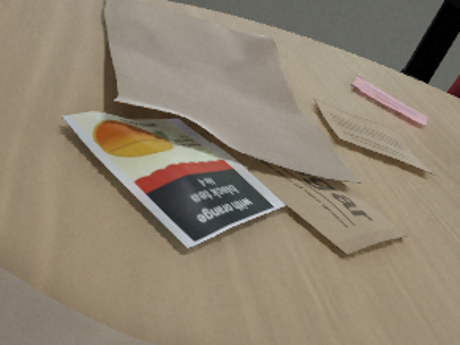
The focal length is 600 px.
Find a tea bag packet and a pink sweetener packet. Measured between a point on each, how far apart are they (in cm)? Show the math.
Tea bag packet: at (203, 178), depth ≈ 20.0 cm
Pink sweetener packet: at (389, 103), depth ≈ 42.6 cm
Gap across the image ≈ 10.0 cm
Depth gap = 42.6 - 20.0 = 22.6 cm
Distance = √(gap across the image² + depth gap²) = √(10.0² + 22.6²) = 24.7 cm
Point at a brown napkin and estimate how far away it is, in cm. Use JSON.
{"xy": [149, 64], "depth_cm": 27.5}
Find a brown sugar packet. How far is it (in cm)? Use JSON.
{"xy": [392, 143], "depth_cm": 34.8}
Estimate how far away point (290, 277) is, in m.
0.186
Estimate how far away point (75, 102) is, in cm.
21.9
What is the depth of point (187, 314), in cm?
15.1
